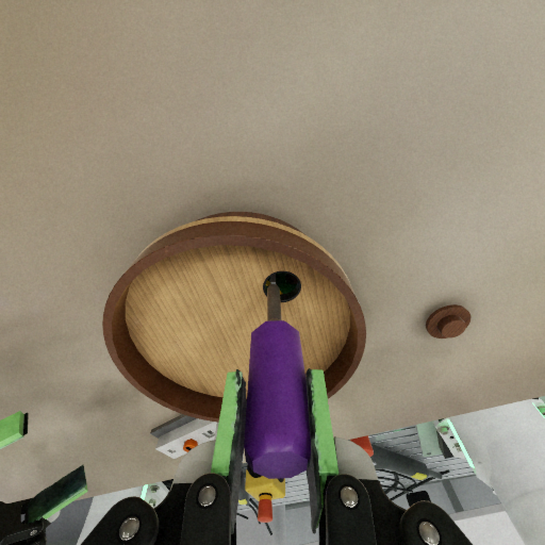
Need depth of the screwdriver at (273,357) from the camera.

4.6 inches

How far off is the plug at (445,326) from whoever took this picture?

9.8 inches

Please tell me whether point (293,121) or point (47,223) is farther from the camera.

point (47,223)

How much distance separates the camera from point (306,333)?

8.3 inches

